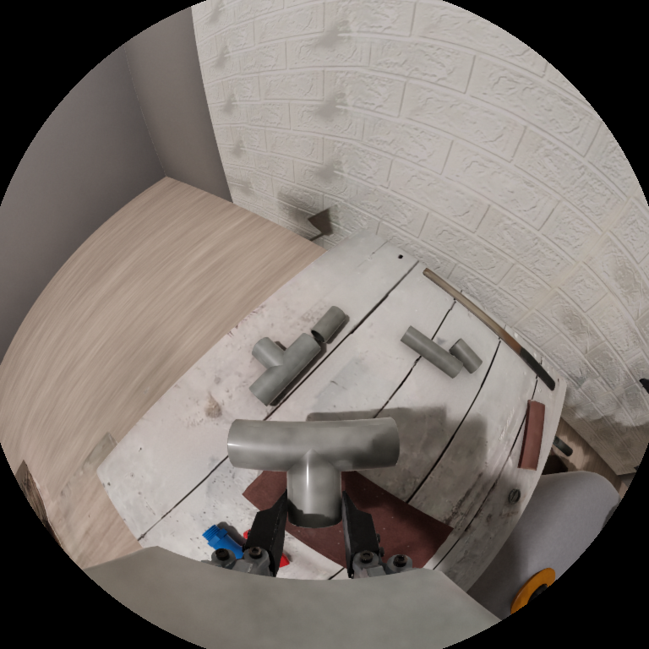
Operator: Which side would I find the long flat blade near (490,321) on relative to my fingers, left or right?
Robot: Right, that's it.
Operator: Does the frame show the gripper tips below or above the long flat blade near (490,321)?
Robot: The gripper tips appear below the long flat blade near (490,321) in the frame.
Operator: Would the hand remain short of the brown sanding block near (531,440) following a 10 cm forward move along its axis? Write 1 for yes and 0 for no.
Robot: 0
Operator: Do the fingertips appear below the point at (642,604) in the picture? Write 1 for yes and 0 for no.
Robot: 0.
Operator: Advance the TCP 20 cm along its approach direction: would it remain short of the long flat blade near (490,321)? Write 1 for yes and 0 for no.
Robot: 0
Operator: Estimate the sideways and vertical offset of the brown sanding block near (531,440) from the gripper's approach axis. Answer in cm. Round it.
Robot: The gripper should go 27 cm right and 4 cm down.
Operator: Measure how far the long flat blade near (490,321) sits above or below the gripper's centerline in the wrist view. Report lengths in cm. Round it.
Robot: Nudge it 12 cm up.
